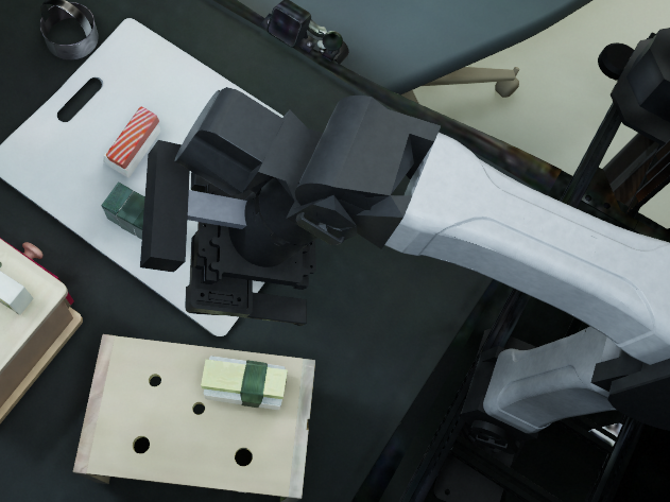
The straight-line distance between the egg sushi seen at (252, 391) and the small round grey container seen at (83, 17) is 54 cm.
The width of the small round grey container seen at (83, 17) is 7 cm.
The estimated length of the egg sushi seen at (252, 391) is 7 cm.
